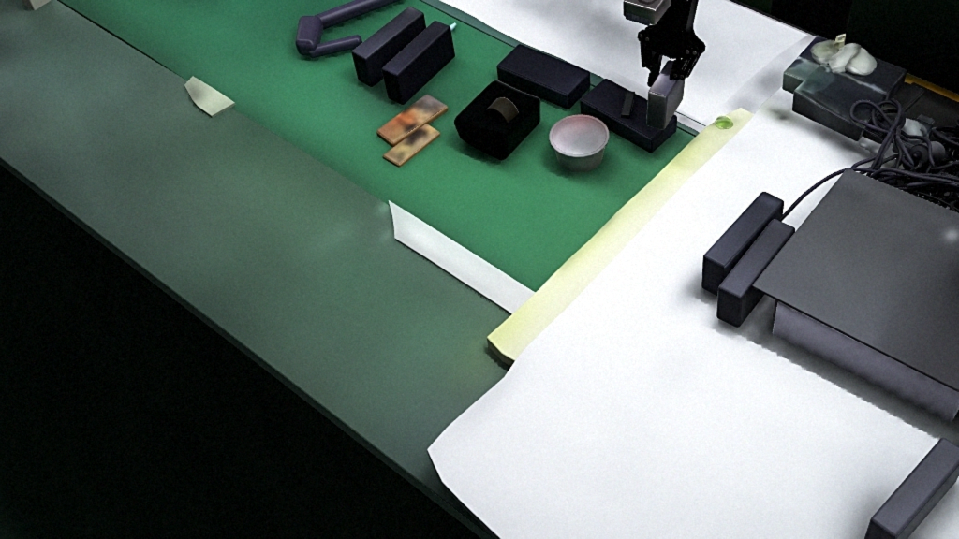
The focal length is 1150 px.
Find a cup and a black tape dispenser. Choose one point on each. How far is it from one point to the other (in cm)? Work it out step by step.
Cup: at (583, 142), depth ≈ 165.8 cm
Black tape dispenser: at (490, 117), depth ≈ 169.3 cm
Difference in the image plane ≈ 14.0 cm
Depth difference = 169.3 − 165.8 = 3.5 cm
Straight-line distance = √(difference in the image plane² + depth difference²) = √(14.0² + 3.5²) = 14.4 cm
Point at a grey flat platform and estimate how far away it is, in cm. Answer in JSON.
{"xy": [879, 313], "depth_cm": 132.9}
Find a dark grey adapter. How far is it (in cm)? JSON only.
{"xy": [930, 485], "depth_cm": 120.0}
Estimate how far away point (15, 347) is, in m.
2.502
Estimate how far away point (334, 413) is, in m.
1.452
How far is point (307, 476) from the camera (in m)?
2.227
